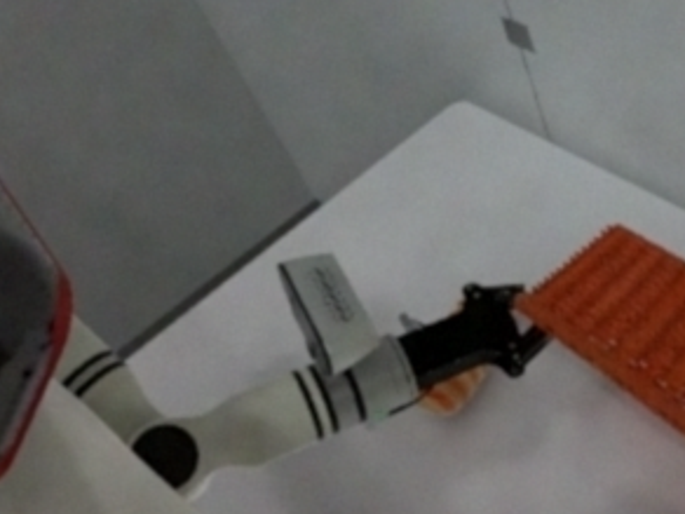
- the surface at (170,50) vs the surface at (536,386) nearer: the surface at (536,386)
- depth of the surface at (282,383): 26.6 in
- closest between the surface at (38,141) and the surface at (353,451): the surface at (353,451)
